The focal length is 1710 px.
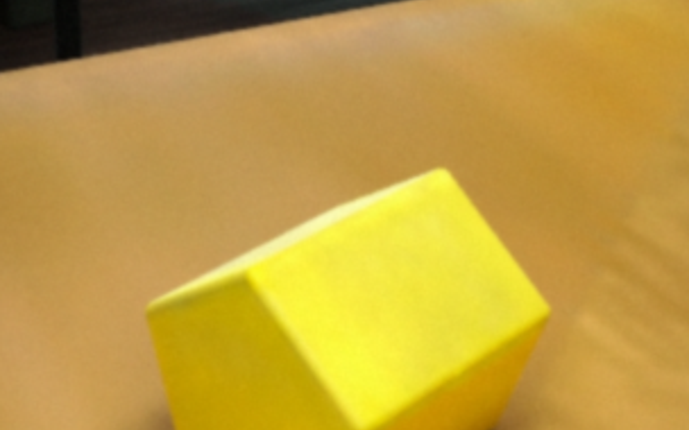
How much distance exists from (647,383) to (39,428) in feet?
0.31

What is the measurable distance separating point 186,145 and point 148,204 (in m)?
0.02

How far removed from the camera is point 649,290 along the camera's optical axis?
29.0 centimetres

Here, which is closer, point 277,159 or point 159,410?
point 159,410

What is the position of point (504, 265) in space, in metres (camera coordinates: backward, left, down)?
(-0.237, -0.022, 0.007)

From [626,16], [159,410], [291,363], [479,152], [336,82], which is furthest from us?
[626,16]

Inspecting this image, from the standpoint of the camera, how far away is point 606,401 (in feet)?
0.86

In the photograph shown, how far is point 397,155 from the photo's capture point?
0.33m

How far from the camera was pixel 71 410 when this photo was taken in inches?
9.95

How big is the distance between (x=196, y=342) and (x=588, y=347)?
2.97 inches

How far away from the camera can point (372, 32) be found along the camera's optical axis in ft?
1.25

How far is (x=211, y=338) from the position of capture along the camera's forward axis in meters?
0.22

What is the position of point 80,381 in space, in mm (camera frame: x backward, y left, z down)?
(-259, 40, 25)

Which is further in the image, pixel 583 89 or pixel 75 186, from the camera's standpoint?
pixel 583 89

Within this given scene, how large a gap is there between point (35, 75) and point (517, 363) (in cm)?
15.2

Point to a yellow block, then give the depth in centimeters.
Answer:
(282,374), 21.7 centimeters

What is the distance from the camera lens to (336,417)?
21.2cm

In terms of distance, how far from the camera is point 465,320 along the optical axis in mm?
228
